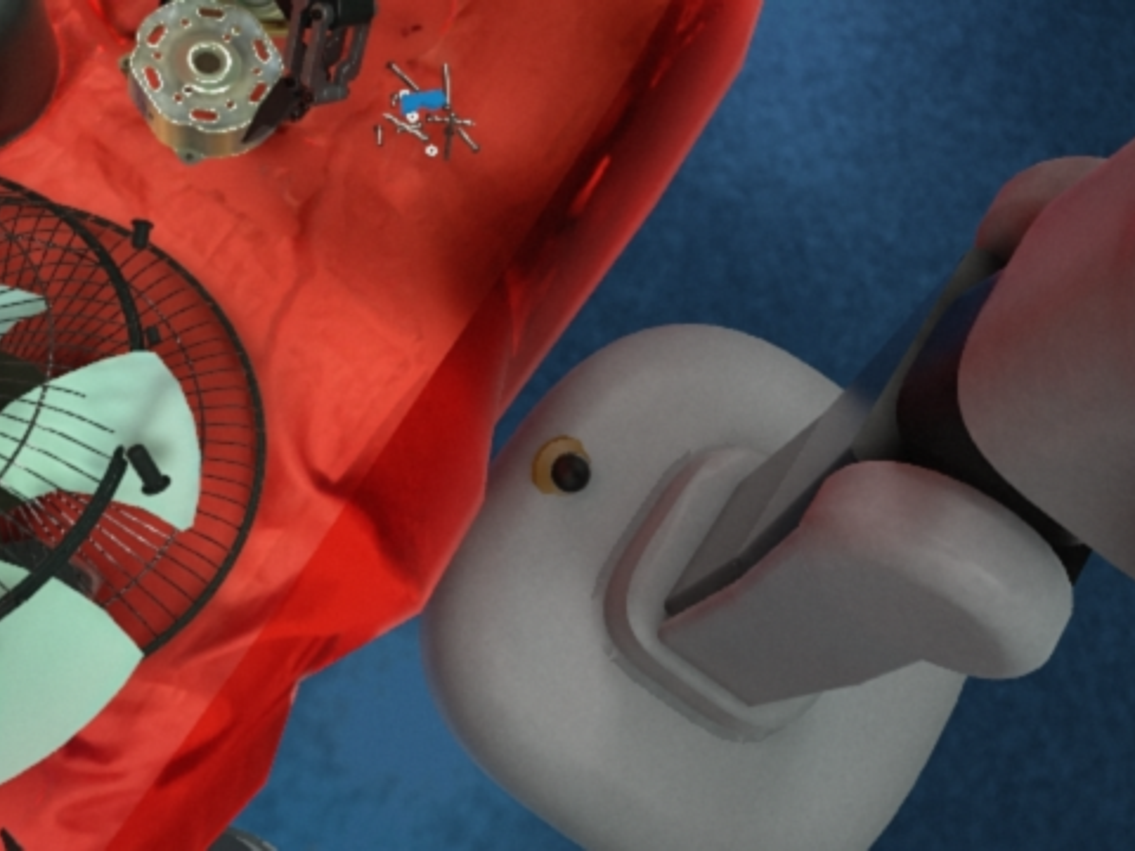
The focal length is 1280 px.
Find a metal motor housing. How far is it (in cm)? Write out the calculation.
Pixel: (211, 83)
Opposite edges: (144, 119), (269, 35)
Size in the image = sqrt((269 - 144)^2 + (119 - 35)^2) = 151 px
Physical size: about 8.0 cm
Depth = focal length * physical size / size in the image = 1280 * 8.0 / 151 = 67.8 cm
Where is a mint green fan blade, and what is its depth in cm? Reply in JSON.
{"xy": [76, 658], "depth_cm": 58.4}
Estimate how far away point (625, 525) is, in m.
1.28
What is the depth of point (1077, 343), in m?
0.50
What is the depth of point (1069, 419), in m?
0.52
